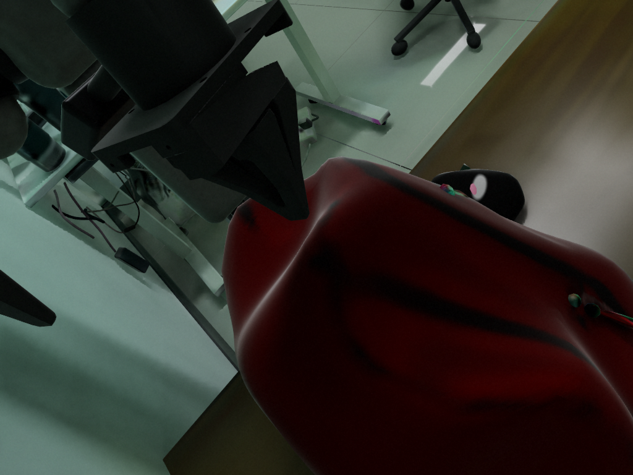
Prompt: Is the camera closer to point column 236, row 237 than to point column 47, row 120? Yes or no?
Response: Yes.

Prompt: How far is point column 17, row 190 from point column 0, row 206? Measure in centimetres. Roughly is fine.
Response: Approx. 30 centimeters.

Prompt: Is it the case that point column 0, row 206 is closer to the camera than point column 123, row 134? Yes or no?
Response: No.

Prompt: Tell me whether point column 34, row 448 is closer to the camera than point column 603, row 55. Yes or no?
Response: Yes.

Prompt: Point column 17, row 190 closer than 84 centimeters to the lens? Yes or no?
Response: No.

